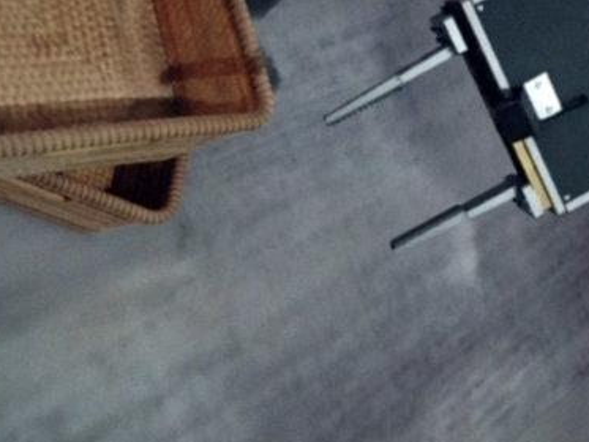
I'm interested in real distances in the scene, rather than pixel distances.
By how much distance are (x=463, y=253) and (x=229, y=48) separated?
0.612 meters

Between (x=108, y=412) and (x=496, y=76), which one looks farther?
(x=108, y=412)

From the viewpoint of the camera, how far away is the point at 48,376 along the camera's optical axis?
0.817 metres

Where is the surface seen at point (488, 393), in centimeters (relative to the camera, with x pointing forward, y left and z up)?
(122.5, -27.1, -24.1)

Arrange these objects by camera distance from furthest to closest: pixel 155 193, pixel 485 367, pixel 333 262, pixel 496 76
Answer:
pixel 485 367 > pixel 333 262 > pixel 155 193 > pixel 496 76

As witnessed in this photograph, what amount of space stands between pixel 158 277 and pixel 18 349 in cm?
16.3

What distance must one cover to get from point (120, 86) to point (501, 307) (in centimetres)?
72.6

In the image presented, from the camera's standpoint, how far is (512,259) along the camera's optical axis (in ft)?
4.320

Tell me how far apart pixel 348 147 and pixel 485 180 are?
11.16 inches

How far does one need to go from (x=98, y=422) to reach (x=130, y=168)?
0.243 metres

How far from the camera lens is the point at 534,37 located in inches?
22.08

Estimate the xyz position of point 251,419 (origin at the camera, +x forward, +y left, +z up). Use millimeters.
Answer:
(956, 45, -213)

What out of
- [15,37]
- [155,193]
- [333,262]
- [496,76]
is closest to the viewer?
[496,76]

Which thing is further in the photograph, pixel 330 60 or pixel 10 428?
pixel 330 60

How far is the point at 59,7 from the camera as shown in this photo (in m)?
0.736

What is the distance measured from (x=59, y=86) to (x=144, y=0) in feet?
0.407

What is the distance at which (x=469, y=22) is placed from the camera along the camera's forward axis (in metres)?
0.555

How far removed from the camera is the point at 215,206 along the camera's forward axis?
0.974 meters

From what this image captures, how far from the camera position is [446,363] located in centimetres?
117.7

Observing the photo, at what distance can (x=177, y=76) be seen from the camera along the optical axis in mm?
790

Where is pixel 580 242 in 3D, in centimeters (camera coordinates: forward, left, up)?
(145.0, -47.4, -3.5)

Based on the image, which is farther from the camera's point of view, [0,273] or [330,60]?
[330,60]

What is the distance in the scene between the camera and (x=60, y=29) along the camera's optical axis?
28.90 inches
